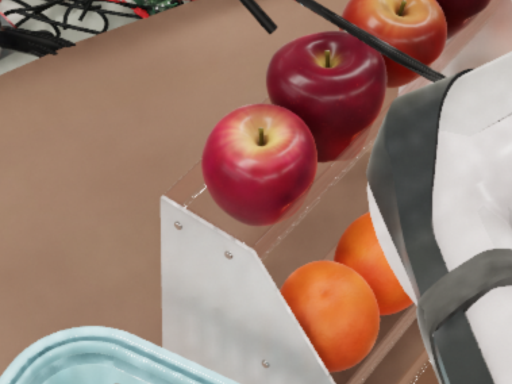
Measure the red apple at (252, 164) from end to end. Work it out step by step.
True size ≈ 8.1 cm
Endpoints: (215, 202), (299, 118)
Size in the image = √((299 − 215)² + (202 − 118)²) = 119 px
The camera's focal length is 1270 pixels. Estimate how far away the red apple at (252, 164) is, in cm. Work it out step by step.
Distance from the camera = focal length × true size / size in the image = 1270 × 8.1 / 119 = 86.4 cm
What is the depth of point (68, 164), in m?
1.19
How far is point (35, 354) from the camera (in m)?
0.83
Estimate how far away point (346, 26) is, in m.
0.56
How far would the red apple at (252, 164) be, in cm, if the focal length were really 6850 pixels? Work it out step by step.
Distance from the camera = focal length × true size / size in the image = 6850 × 8.1 / 119 = 466.3 cm
